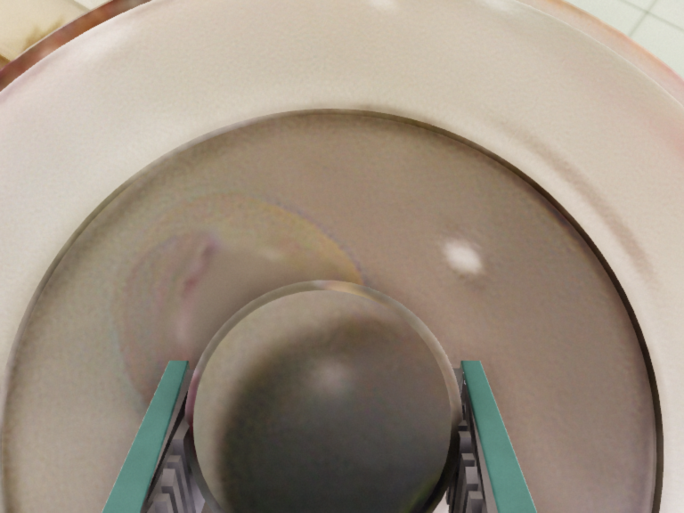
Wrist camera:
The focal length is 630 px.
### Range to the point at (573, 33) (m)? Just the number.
0.195

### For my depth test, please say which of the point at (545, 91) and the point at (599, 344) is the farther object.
point at (545, 91)

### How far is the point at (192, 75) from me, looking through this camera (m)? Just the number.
0.179

